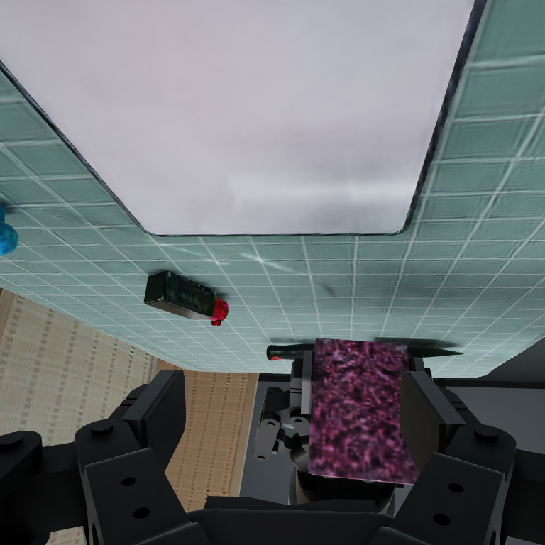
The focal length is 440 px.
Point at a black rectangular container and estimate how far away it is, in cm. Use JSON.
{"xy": [190, 301], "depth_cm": 49.9}
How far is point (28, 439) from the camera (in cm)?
9.9
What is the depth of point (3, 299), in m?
0.611
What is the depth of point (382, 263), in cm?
43.4
